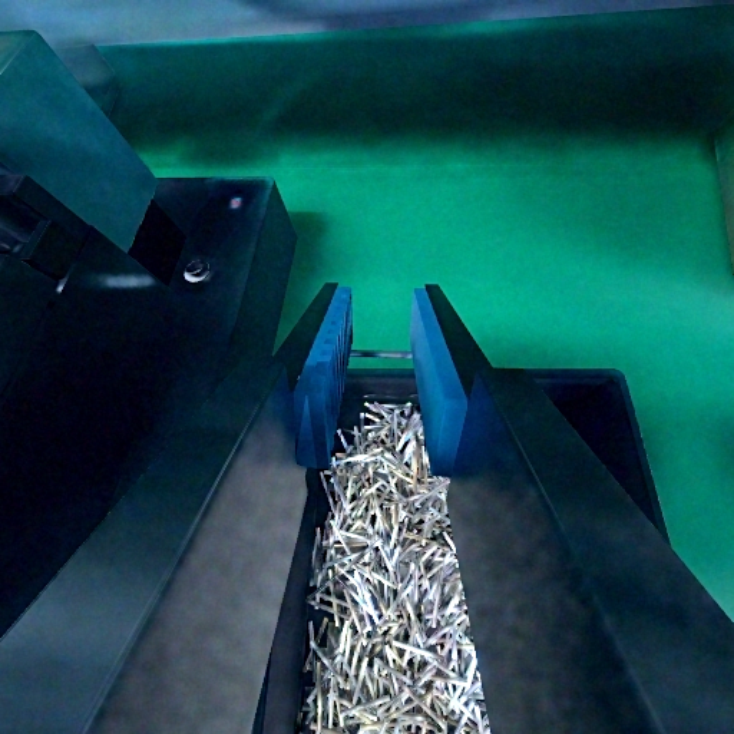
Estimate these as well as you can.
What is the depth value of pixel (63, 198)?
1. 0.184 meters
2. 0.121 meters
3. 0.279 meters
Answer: 2.
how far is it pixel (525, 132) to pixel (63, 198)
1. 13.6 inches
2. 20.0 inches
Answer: 1.
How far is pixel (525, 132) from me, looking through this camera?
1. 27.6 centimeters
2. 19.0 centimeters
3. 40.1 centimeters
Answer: 1.
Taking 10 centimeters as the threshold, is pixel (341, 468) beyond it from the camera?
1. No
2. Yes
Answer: 2.
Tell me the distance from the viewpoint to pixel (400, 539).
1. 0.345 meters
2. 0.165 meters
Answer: 2.
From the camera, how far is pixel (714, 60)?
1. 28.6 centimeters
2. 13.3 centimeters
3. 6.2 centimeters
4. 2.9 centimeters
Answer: 1.
